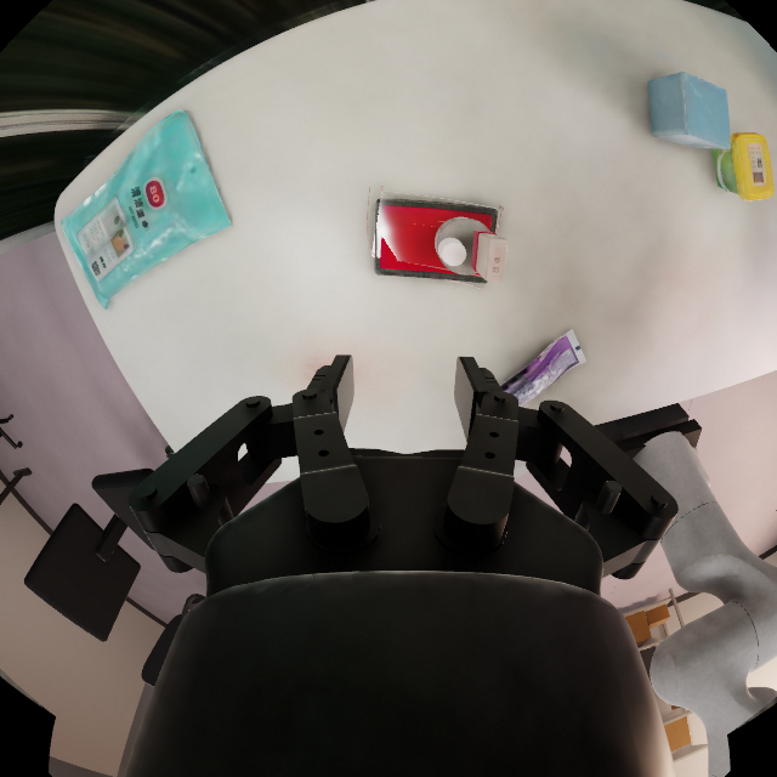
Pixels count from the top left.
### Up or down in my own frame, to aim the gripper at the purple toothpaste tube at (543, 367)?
down

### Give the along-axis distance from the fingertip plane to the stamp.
12.7 cm

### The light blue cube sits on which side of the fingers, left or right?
right

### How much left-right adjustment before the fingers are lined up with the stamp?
right 6.2 cm

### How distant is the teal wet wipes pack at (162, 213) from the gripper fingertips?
37.1 cm

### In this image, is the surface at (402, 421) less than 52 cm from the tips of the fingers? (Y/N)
Y

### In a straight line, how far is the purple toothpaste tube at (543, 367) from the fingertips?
30.6 cm

